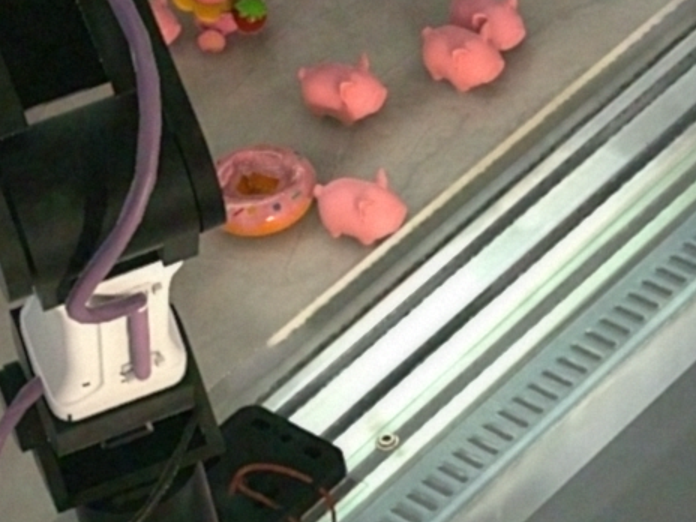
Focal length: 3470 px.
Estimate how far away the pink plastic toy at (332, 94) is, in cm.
191.8
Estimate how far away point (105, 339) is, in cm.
144.0
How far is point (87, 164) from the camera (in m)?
1.309
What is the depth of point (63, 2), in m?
1.364
